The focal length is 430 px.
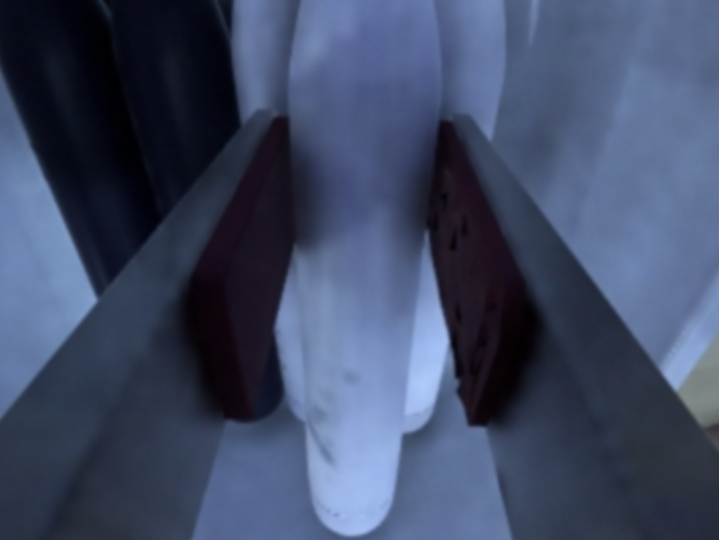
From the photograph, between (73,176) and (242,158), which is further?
(73,176)

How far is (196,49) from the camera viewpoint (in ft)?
0.261

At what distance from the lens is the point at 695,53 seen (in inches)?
2.52

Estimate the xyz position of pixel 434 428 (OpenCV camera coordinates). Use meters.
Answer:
(0.027, 0.054, 0.162)

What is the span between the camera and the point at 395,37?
0.052 metres

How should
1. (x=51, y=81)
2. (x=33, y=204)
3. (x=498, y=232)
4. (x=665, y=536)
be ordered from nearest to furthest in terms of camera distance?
1. (x=665, y=536)
2. (x=498, y=232)
3. (x=51, y=81)
4. (x=33, y=204)

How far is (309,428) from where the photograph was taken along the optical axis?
107 millimetres

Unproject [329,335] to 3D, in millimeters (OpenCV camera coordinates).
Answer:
(-5, 11, 82)

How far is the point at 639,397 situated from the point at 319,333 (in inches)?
2.36

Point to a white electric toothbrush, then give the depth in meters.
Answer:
(391, 85), 0.054 meters

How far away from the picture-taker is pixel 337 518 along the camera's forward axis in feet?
0.395

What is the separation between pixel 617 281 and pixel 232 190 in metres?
0.077

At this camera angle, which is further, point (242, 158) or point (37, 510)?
point (242, 158)

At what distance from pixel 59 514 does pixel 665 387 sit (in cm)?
3.6

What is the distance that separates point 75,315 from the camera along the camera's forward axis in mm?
145

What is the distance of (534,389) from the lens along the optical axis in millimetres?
37

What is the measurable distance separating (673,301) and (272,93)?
0.265ft

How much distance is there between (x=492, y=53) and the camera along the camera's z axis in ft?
0.259
